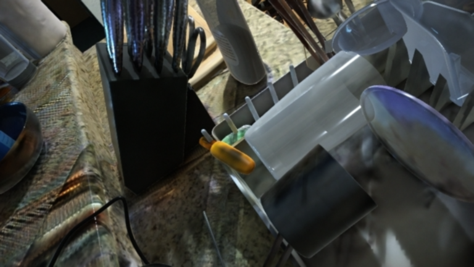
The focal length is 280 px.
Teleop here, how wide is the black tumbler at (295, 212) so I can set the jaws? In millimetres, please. 87
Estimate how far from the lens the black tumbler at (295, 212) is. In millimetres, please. 267
